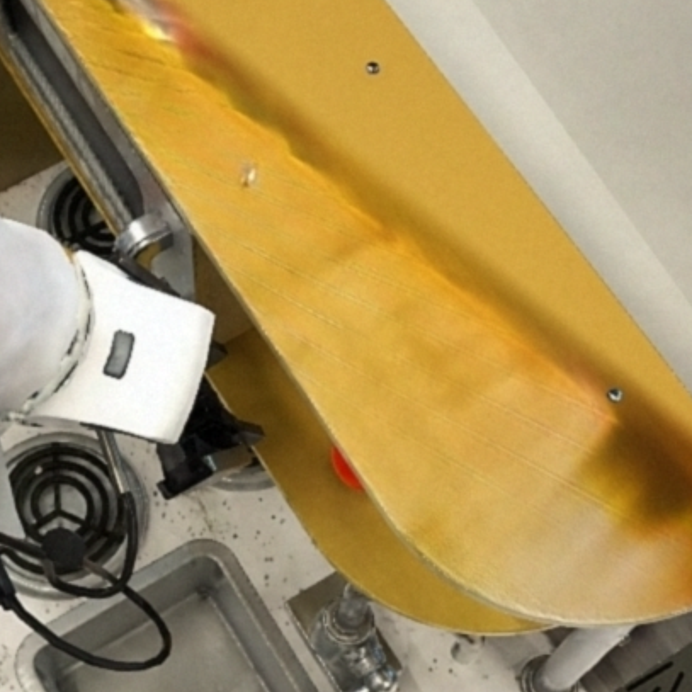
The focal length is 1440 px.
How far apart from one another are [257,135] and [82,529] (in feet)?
1.426

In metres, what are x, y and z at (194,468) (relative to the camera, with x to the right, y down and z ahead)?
(-0.076, 0.062, 0.722)

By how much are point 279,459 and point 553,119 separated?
1189 mm

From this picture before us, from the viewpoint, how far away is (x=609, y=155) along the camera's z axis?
195.3cm

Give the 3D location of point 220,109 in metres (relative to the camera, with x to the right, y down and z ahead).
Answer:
(-0.068, -0.128, 0.783)

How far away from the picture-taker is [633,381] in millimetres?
734

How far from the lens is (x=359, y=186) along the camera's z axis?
769 millimetres

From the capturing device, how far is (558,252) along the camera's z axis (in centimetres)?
76.1

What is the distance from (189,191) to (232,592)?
0.442m

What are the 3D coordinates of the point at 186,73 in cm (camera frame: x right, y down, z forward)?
(-8.7, -14.9, 79.1)

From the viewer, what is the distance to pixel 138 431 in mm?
623

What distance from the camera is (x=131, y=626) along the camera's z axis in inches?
44.94

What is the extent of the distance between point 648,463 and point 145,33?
35.8cm

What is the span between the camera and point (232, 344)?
3.014ft

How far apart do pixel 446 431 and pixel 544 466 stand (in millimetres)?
51

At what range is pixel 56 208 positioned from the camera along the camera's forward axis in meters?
1.206

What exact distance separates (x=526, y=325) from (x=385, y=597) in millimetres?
209

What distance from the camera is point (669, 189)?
1.938 meters
